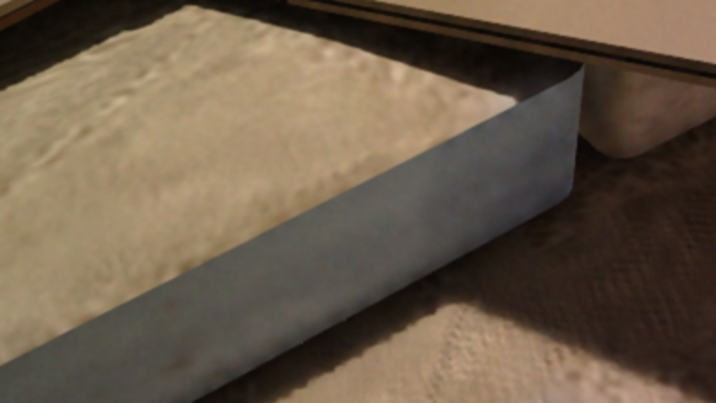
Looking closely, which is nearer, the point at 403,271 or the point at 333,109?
the point at 333,109

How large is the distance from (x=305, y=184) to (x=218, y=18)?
0.078 metres

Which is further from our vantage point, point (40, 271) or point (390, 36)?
point (390, 36)

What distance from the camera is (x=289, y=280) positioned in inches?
7.63

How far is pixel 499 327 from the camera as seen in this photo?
0.694 ft

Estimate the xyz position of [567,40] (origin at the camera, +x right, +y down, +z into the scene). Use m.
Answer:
(0.053, -0.041, 0.162)

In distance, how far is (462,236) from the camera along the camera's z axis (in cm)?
21.7

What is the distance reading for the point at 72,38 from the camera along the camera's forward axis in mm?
231

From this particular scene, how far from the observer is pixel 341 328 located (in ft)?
0.739

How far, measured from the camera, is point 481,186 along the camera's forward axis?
200 mm

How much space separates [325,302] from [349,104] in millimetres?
64

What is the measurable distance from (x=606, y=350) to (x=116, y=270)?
5.54 inches

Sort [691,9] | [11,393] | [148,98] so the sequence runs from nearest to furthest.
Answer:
[691,9] → [11,393] → [148,98]

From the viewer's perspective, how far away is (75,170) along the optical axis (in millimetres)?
191

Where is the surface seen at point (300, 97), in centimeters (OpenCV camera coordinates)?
(-1.6, -3.0, 19.2)

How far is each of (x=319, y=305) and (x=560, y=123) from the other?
9.3 cm

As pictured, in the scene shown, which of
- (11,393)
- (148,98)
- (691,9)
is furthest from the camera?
(148,98)

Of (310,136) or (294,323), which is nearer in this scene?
(310,136)

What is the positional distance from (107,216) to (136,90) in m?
0.046

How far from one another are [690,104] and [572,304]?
0.083 meters

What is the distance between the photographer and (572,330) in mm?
205

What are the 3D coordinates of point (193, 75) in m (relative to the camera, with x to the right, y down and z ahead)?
(-0.049, -0.038, 0.205)

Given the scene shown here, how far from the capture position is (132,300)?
6.74 inches
